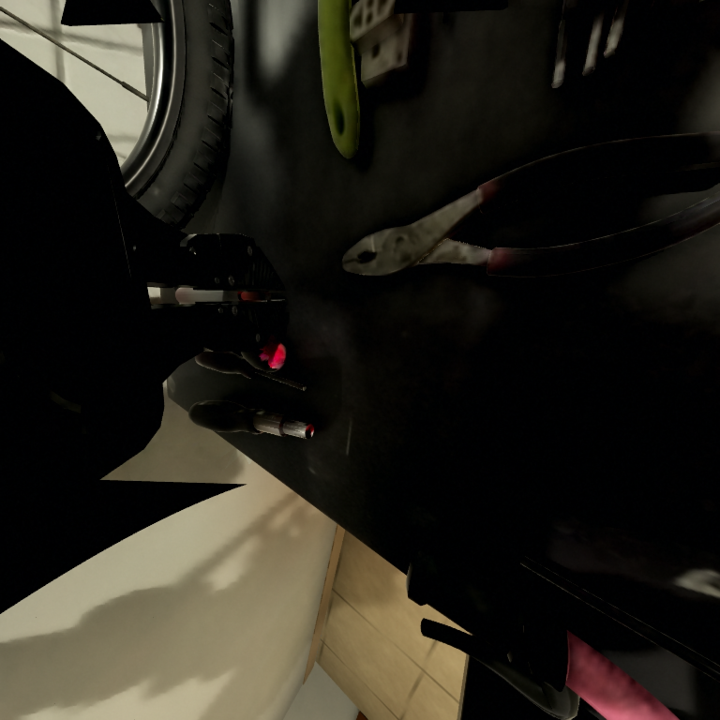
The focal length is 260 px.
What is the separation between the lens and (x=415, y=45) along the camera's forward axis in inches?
5.25

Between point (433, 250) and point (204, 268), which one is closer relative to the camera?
point (204, 268)

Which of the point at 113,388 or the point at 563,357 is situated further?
the point at 563,357

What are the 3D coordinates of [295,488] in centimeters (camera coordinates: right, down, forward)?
(-6.6, 13.3, 26.7)

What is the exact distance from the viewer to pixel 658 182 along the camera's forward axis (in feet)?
0.345

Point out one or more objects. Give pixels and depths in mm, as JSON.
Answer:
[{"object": "pink bike", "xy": [472, 606], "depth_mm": 155}, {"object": "dark grey power plug", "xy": [589, 22], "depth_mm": 98}, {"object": "green knife", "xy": [342, 75], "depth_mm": 143}, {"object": "pliers", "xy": [556, 172], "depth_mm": 110}]

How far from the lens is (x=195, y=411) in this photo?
280 mm

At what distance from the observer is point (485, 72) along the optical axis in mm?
126

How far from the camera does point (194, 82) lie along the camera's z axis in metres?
0.184

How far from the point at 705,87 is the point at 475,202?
8.0cm

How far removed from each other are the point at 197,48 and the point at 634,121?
263 mm

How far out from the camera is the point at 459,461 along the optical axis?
0.171 meters

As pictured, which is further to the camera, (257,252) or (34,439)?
(257,252)

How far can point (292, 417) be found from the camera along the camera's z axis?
24.8 cm

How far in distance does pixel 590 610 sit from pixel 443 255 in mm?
221

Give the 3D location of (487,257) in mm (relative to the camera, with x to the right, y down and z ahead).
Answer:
(66, -53, 135)

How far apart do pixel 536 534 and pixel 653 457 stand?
76mm

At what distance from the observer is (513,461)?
15.5cm
